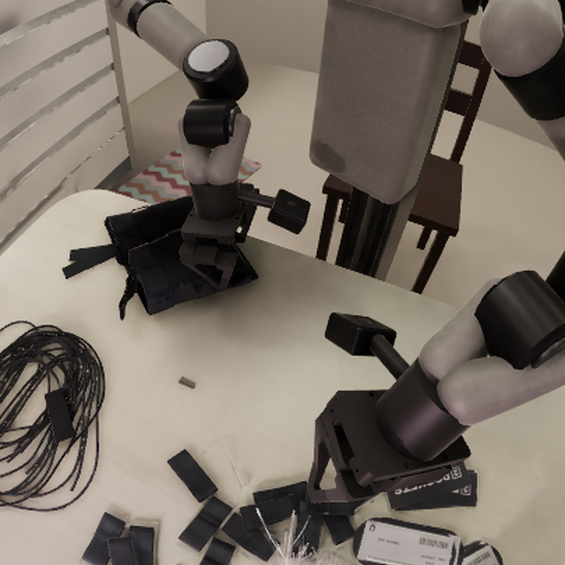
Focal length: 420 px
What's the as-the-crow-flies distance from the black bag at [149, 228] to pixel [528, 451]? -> About 0.594 m.
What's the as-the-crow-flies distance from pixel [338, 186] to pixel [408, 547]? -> About 1.038 m.
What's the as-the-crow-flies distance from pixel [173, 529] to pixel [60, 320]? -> About 0.308 m.
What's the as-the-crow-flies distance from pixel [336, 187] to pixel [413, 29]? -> About 0.815 m.
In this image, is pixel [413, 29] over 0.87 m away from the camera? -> No.
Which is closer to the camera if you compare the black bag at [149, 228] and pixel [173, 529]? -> Pixel [173, 529].
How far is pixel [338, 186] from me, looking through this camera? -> About 1.235 m.
